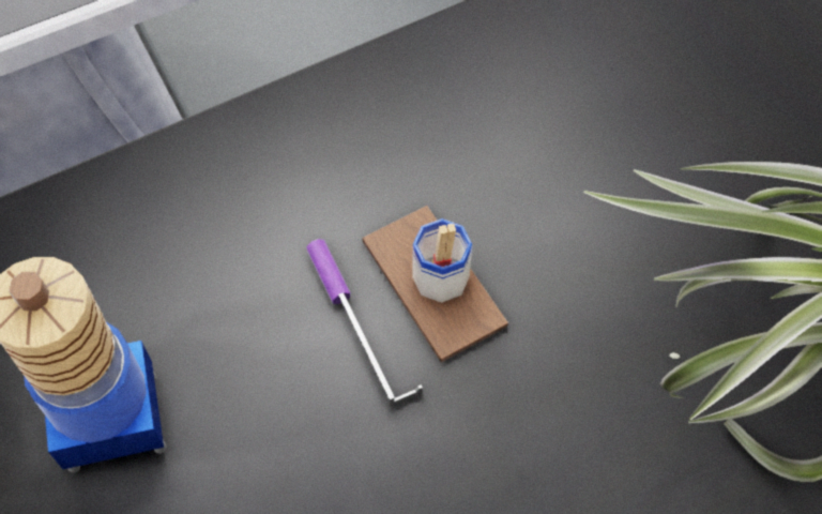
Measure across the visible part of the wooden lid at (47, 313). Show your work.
Actual size ≈ 7.5 cm
Edge pixels: (47, 257), (47, 359)
Size in pixels = 359 - 257 = 102 px
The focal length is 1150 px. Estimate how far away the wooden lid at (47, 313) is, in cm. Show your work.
Depth = focal length * actual size / size in pixels = 1150 * 7.5 / 102 = 84.6 cm
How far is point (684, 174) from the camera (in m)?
1.170
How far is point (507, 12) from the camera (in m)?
1.271
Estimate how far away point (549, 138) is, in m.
1.190
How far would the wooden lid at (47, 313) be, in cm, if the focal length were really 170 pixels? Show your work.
Depth = focal length * actual size / size in pixels = 170 * 7.5 / 102 = 12.5 cm
